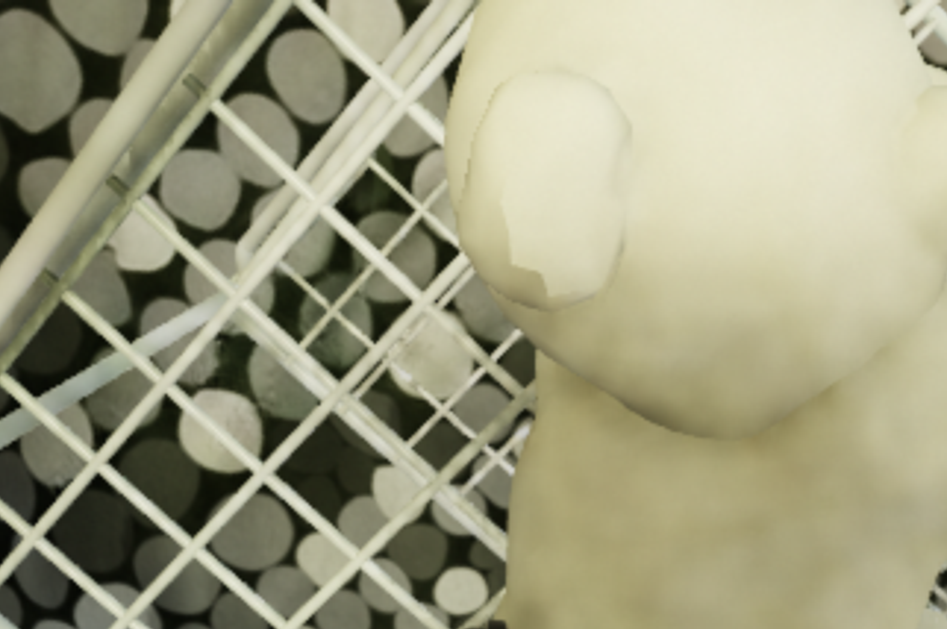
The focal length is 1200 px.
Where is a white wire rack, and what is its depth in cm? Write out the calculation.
Position in the image: (86, 221)
Edges: (41, 207), (488, 518)
Apparent span = sqrt((488 - 41)**2 + (518 - 207)**2) = 545 px
Real span ~ 10.2 cm
Distance = focal length * real span / apparent span = 1200 * 10.2 / 545 = 22.5 cm
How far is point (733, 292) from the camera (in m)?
0.148
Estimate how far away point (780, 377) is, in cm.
15.6
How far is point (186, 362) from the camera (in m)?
0.244
